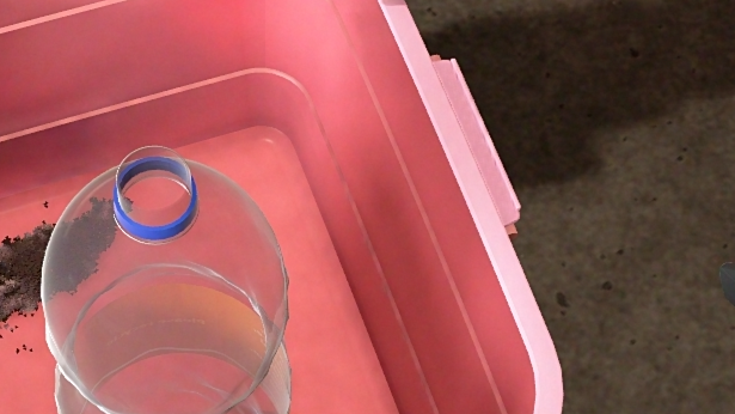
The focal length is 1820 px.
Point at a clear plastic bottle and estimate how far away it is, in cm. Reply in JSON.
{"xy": [189, 338], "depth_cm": 66.6}
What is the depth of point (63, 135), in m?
1.016
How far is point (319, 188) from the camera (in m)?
1.039
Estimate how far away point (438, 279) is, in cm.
88.1
